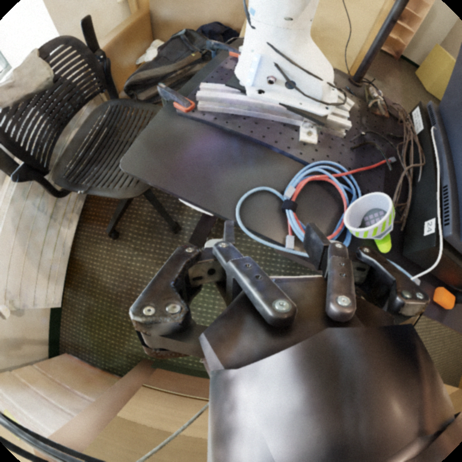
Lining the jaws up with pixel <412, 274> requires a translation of 34.9 cm right and 15.1 cm down.
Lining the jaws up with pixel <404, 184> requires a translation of 37.6 cm right and 0.7 cm up.
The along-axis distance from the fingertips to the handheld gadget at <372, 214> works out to 14.9 cm.
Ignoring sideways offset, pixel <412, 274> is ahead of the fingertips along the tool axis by 10.5 cm.
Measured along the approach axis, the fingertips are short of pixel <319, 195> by 19.9 cm.
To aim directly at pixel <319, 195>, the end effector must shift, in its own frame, down.
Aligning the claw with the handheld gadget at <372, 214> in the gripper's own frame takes 21.9 cm right and 3.9 cm down.
